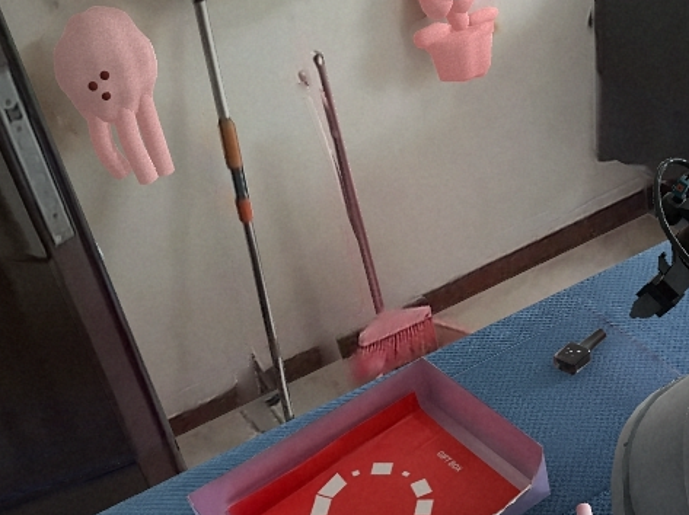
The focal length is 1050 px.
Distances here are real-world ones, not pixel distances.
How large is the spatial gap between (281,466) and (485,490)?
234 mm

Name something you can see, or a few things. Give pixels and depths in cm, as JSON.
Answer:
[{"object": "open cardboard box", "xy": [516, 458], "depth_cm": 115.4}, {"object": "black nail polish bottle", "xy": [570, 360], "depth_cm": 127.2}]

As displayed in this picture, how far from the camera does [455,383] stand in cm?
120.6

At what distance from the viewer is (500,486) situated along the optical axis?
3.742ft

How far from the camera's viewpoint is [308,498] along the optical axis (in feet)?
3.896

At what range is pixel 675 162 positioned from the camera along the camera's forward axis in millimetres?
1054

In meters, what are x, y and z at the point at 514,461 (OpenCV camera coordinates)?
(0.191, 0.229, 1.161)

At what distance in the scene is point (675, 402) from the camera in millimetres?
442

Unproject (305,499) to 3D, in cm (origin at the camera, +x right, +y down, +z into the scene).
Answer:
(-4.4, 27.4, 118.7)

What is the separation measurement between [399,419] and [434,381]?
62mm

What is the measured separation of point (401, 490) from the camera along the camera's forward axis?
116.9 centimetres

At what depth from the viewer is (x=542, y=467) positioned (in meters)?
1.096

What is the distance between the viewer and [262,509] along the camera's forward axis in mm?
1185

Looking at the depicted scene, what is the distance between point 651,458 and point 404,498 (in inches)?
29.16
